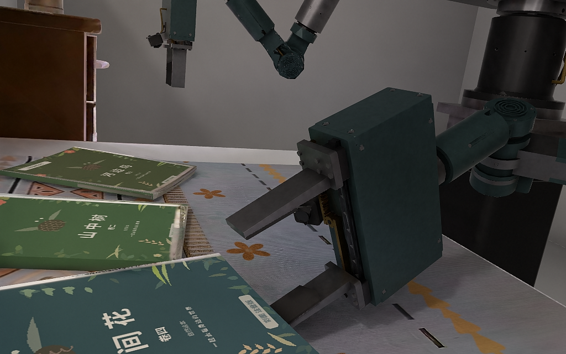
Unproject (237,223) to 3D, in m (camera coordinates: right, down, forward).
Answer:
(-0.029, 0.030, 0.290)

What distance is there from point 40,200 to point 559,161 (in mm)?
569

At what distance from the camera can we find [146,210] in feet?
1.85

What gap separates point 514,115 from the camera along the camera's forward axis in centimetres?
41.6

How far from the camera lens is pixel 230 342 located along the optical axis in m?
0.28

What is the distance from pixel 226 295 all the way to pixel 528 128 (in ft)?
1.01

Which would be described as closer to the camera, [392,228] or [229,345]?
[229,345]

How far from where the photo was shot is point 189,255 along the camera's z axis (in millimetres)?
478

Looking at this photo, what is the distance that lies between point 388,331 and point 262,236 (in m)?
0.21

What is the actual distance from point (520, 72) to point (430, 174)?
13.88 inches

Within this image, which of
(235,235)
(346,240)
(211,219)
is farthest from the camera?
(211,219)

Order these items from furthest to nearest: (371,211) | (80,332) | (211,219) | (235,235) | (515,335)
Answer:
1. (211,219)
2. (235,235)
3. (515,335)
4. (371,211)
5. (80,332)

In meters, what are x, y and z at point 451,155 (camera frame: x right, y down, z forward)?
(0.138, -0.017, 0.372)

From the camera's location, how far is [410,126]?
32.5cm

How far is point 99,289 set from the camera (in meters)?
0.32

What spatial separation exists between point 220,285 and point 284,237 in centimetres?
21.7

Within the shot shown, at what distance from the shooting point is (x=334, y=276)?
36.0 centimetres

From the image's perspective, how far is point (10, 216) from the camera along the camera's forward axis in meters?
0.50

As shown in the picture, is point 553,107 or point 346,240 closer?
point 346,240

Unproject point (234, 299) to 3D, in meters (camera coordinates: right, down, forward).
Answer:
(-0.035, 0.088, 0.328)

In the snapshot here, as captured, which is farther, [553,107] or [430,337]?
[553,107]

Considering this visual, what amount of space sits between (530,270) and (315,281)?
1.549ft

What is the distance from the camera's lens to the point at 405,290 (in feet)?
1.50
